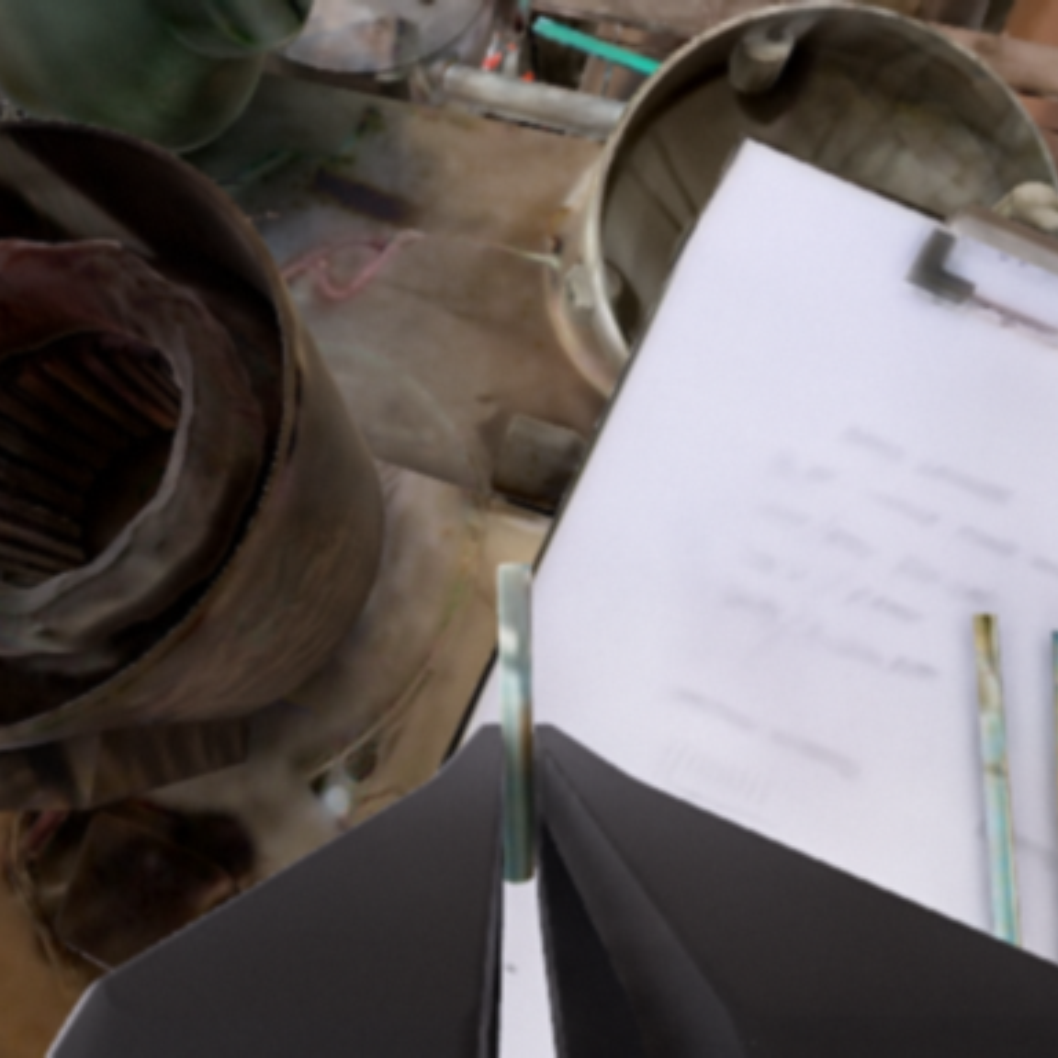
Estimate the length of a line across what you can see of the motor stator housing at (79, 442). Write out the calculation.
Actual span ≈ 16.7 cm
Endpoints: (79, 124), (79, 809)
Span in the image = 809 − 124 = 685 px
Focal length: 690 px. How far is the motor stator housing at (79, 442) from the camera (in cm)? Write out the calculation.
Depth = focal length × actual span / span in the image = 690 × 16.7 / 685 = 16.8 cm
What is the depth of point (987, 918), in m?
0.17
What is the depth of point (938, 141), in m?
0.25
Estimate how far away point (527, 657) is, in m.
0.10
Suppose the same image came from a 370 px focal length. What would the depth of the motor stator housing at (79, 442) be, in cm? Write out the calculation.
Depth = focal length × actual span / span in the image = 370 × 16.7 / 685 = 9.0 cm
